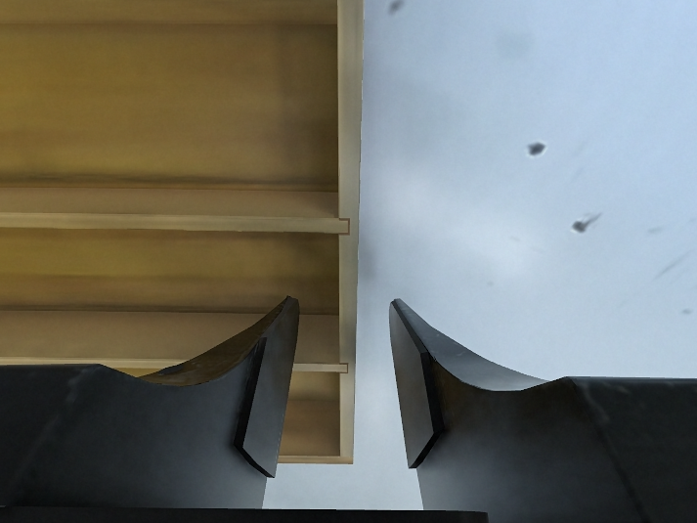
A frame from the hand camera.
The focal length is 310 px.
Can you confirm the jaws are lined up with the spot at pixel (269, 91) to within 3 centimeters? Answer yes or no. Answer: No.
Can you confirm the jaws are lined up with the spot at pixel (91, 201) to within 4 centimeters? Answer yes or no. Answer: No.
The gripper must shift which way to line up with the spot at pixel (68, 301), left or right? Reply in plain English. Answer: In the photo, the spot at pixel (68, 301) is found to the left of the gripper.
After going 7 centimeters forward, am I still short of the spot at pixel (269, 91)? Answer yes or no. Answer: No.
Report the depth value at the spot at pixel (68, 301). Reply in plain English. Answer: The distance between the lens and the spot at pixel (68, 301) is 16.7 centimeters.
